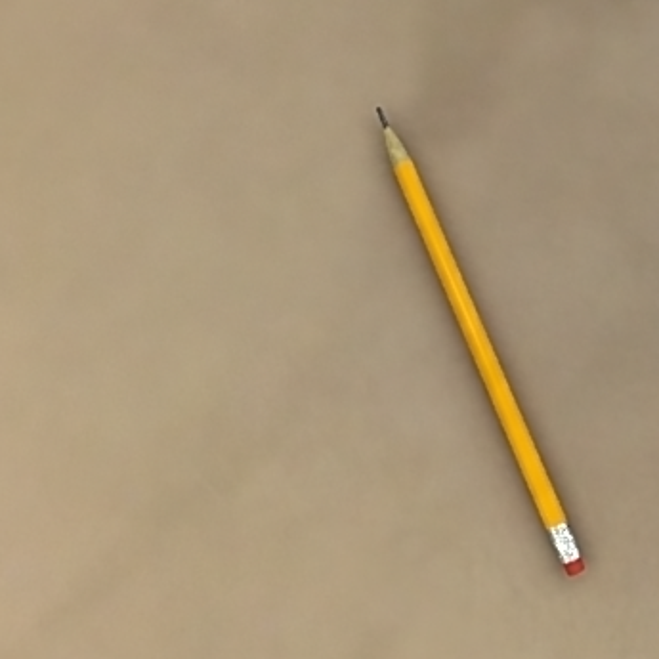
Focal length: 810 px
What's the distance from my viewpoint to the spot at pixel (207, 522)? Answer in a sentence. The z-distance from the camera to the spot at pixel (207, 522) is 31.2 centimeters.
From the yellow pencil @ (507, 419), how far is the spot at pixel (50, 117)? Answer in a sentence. A string stretched from the yellow pencil @ (507, 419) to the spot at pixel (50, 117) would measure 21.4 centimeters.
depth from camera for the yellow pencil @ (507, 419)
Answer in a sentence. Measured from the camera, the yellow pencil @ (507, 419) is 29.2 centimeters away.
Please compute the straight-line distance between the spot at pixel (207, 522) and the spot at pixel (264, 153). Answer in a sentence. The vector from the spot at pixel (207, 522) to the spot at pixel (264, 153) has a length of 13.6 centimeters.
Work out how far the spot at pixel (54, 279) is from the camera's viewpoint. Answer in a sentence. Relative to the camera, the spot at pixel (54, 279) sits at a depth of 32.8 centimeters.
